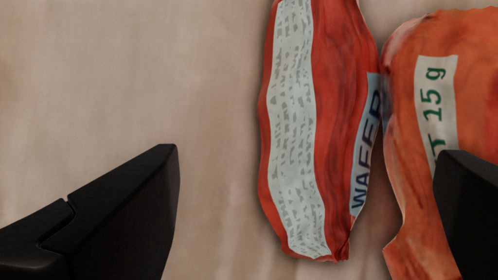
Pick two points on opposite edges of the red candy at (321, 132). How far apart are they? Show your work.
Actual size ≈ 3.4 cm
Opposite edges: (260, 132), (376, 132)
Size in pixels = 376 - 260 = 116 px
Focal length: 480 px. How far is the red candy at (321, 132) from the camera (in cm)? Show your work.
Depth = focal length · actual size / size in pixels = 480 · 3.4 / 116 = 14.1 cm
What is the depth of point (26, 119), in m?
0.15
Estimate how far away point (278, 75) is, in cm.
13.9
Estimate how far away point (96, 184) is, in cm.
8.1
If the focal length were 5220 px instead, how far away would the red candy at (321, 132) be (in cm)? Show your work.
Depth = focal length · actual size / size in pixels = 5220 · 3.4 / 116 = 153.0 cm
